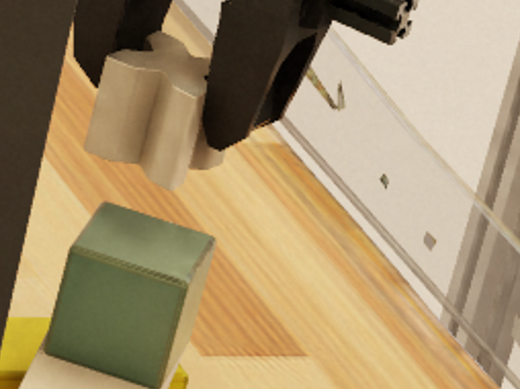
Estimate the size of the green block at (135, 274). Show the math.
Real size ≈ 4.0 cm
Endpoints: (103, 374), (154, 217)
Apparent size = √((154 − 103)² + (374 − 217)²) = 165 px
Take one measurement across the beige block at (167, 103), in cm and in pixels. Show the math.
Real size ≈ 2.7 cm
Endpoints: (139, 163), (190, 55)
Apparent size = √((190 − 139)² + (163 − 55)²) = 119 px
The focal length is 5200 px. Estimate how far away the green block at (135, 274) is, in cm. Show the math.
Distance = focal length × real size / apparent size = 5200 × 4.0 / 165 = 126.1 cm
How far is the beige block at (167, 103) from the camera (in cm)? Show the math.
Distance = focal length × real size / apparent size = 5200 × 2.7 / 119 = 118.0 cm
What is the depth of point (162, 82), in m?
1.18
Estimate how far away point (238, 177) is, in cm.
141.5
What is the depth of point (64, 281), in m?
1.19
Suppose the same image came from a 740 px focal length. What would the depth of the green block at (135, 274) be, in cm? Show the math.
Distance = focal length × real size / apparent size = 740 × 4.0 / 165 = 17.9 cm
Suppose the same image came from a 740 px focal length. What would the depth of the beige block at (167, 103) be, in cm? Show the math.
Distance = focal length × real size / apparent size = 740 × 2.7 / 119 = 16.8 cm
